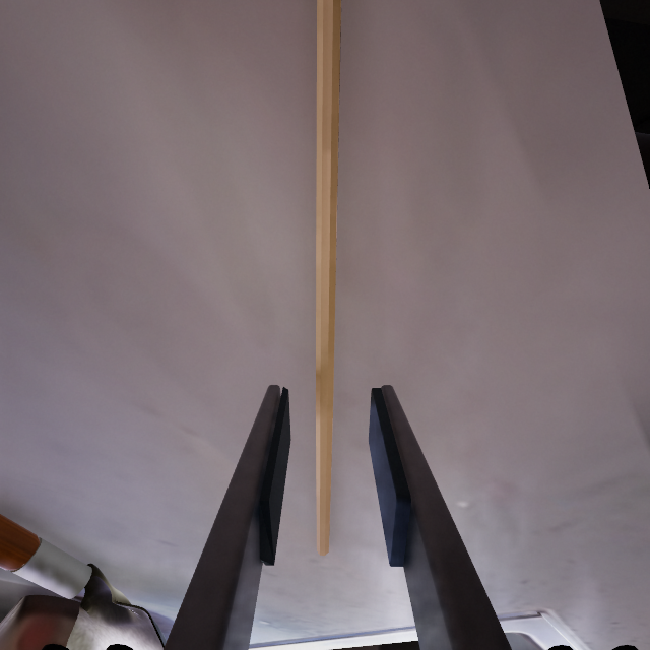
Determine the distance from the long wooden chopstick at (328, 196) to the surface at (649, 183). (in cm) about 63.6cm
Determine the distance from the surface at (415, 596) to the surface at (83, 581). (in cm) about 26.6cm
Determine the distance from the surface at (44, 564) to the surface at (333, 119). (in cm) about 29.5cm
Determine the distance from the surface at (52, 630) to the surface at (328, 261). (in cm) about 38.9cm
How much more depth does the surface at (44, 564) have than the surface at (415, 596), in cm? about 14.6cm
